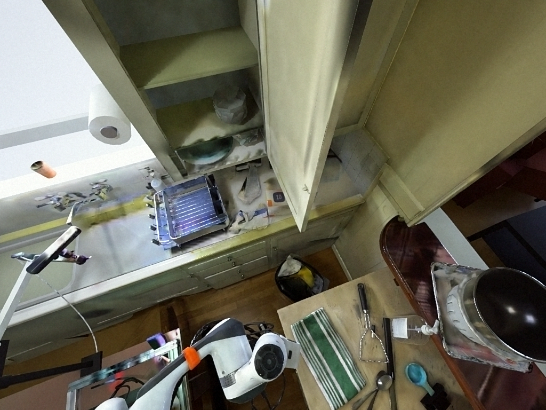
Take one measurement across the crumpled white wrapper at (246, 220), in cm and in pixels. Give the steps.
Real size ~ 22.0 cm
Edges: (229, 226), (267, 214)
Apparent size = sqrt((267 - 229)**2 + (226 - 214)**2) = 40 px
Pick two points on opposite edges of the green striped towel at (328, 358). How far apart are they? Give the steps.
Real size ~ 18.1 cm
Edges: (309, 369), (347, 348)
Apparent size = sqrt((347 - 309)**2 + (369 - 348)**2) = 43 px
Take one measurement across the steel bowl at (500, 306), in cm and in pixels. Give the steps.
Real size ~ 24.5 cm
Edges: (503, 267), (503, 350)
Apparent size = 350 - 267 = 83 px
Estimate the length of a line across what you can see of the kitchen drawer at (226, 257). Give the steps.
Real size ~ 46.2 cm
Edges: (192, 270), (266, 244)
Apparent size = sqrt((266 - 192)**2 + (270 - 244)**2) = 78 px
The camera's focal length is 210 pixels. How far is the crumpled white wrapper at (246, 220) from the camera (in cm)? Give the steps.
Depth = focal length * real size / apparent size = 210 * 22.0 / 40 = 115.5 cm
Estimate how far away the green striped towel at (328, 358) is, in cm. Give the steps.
Depth = focal length * real size / apparent size = 210 * 18.1 / 43 = 88.4 cm
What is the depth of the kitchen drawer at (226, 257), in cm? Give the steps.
Depth = focal length * real size / apparent size = 210 * 46.2 / 78 = 124.4 cm
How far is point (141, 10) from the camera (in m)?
0.69
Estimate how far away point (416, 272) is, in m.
0.91
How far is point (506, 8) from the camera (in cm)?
49.8
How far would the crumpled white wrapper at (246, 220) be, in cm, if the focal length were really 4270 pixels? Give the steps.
Depth = focal length * real size / apparent size = 4270 * 22.0 / 40 = 2348.5 cm
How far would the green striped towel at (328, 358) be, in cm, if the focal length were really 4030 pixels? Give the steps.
Depth = focal length * real size / apparent size = 4030 * 18.1 / 43 = 1696.3 cm
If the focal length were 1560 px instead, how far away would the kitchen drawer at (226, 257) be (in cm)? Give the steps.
Depth = focal length * real size / apparent size = 1560 * 46.2 / 78 = 924.0 cm
